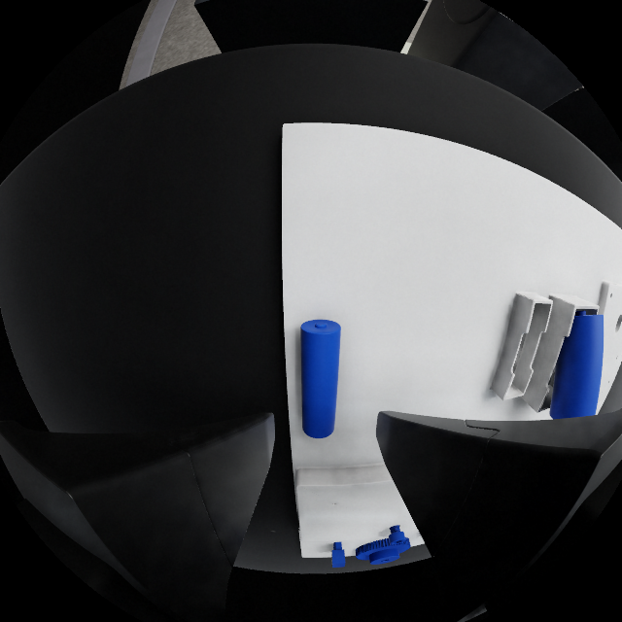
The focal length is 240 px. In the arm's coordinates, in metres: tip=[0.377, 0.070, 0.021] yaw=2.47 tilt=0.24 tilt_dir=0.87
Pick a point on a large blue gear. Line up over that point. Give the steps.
Large blue gear: pixel (382, 548)
Going straight down, the gripper lands at: (325, 406)
Offset right in the image ≈ 0.069 m
Offset up in the image ≈ -0.221 m
Image right, in the arm's axes = (cos(yaw), sin(yaw)) = (cos(2.47), sin(2.47)) = (-0.783, 0.622)
Image up, in the arm's axes = (-sin(yaw), cos(yaw)) = (-0.622, -0.783)
Move = offset right · image right + offset up · image up = 0.069 · (-0.783, 0.622) + (-0.221) · (-0.622, -0.783) = (0.083, 0.216) m
New position = tip + move = (0.377, 0.070) + (0.083, 0.216) = (0.460, 0.286) m
Distance to move = √(0.083² + 0.216²) = 0.231 m
Lined up before moving (within 0.02 m)? 0.231 ≥ 0.02, so no
